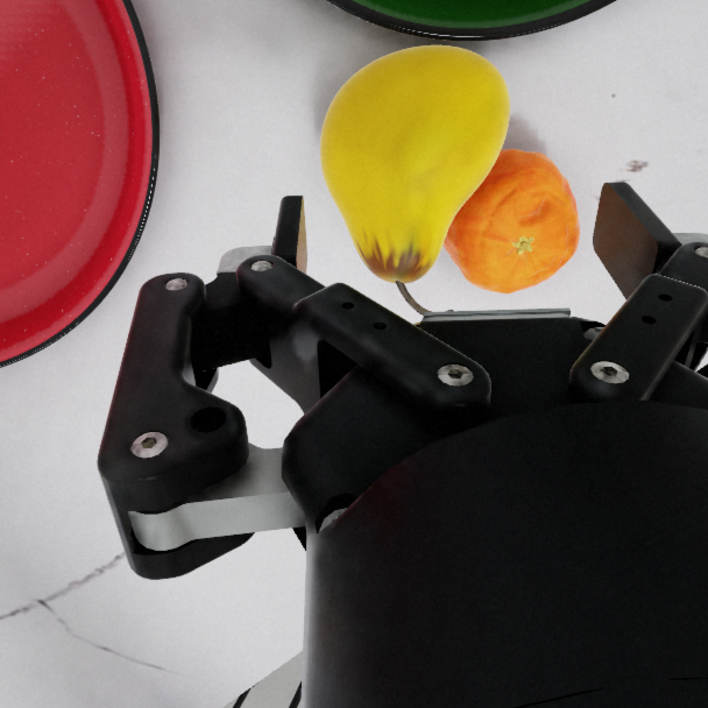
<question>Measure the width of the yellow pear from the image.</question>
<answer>~2.5 in</answer>
